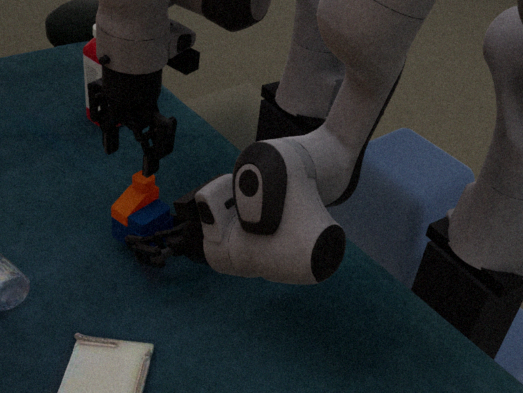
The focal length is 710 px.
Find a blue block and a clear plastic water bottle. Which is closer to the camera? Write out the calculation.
Blue block: at (151, 216), depth ≈ 101.4 cm
Clear plastic water bottle: at (4, 275), depth ≈ 91.6 cm
Depths: 91.6 < 101.4
Answer: clear plastic water bottle
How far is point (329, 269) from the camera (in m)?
0.84
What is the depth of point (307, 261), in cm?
81.7
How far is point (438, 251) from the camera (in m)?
1.19
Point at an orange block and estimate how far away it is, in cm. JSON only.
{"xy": [127, 205], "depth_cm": 101.4}
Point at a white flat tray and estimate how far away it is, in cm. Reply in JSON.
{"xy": [110, 375], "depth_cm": 88.3}
